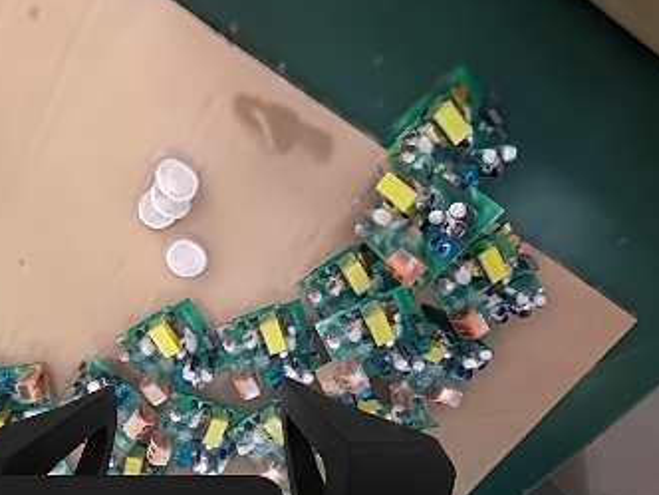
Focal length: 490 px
From the camera's point of view, is the green circuit board at [487, 295] more than 60 centimeters away?
A. No B. Yes

A

Give an estimate of the distance between the point at [84, 124] and the point at [64, 68].
A. 4.6 centimeters B. 8.6 centimeters C. 2.4 centimeters D. 16.3 centimeters

C

Find the depth of the point at [153, 414].
A. 15.0 centimeters B. 9.3 centimeters C. 24.4 centimeters

C

I'd like the distance from the camera to the point at [493, 152].
A. 24.4 centimeters B. 12.9 centimeters

A

